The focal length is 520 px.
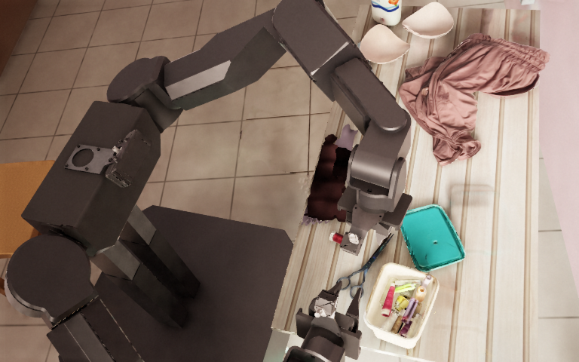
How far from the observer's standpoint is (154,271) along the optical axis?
4.700 ft

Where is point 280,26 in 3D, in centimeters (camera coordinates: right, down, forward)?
(-1.4, -25.5, 85.1)

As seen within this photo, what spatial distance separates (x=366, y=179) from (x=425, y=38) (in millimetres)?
688

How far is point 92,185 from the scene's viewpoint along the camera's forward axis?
86.4 centimetres

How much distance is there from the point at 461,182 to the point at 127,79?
0.696 m

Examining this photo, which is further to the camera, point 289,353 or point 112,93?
point 112,93

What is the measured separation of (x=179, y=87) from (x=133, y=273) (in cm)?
49.9

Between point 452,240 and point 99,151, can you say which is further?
point 452,240

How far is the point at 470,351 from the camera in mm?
859

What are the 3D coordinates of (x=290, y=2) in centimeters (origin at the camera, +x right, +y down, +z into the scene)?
(0.2, -29.6, 85.6)

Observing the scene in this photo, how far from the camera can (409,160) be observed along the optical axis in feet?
3.577

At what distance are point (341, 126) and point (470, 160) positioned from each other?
11.37 inches

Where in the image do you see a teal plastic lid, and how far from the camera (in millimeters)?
(441, 244), 963 millimeters

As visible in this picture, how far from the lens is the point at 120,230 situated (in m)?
0.935

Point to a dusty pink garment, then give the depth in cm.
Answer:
(502,75), 112.3 cm

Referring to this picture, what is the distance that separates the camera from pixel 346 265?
3.220 ft

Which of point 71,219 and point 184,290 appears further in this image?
point 184,290

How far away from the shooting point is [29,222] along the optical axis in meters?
0.860

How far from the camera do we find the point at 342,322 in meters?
0.763
